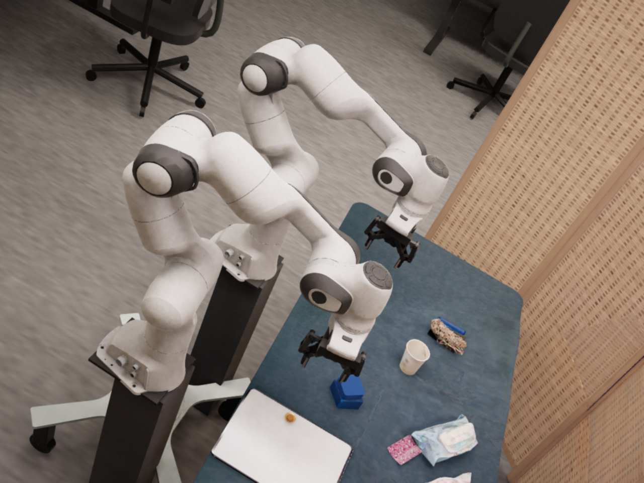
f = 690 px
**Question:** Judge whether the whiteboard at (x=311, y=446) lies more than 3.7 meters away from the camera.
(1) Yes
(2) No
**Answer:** (2) No

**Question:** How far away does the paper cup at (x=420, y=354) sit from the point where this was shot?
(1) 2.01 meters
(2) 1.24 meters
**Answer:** (1) 2.01 meters

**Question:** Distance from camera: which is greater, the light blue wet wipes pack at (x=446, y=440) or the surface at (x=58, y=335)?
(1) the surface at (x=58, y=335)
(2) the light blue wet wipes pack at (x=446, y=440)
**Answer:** (1) the surface at (x=58, y=335)

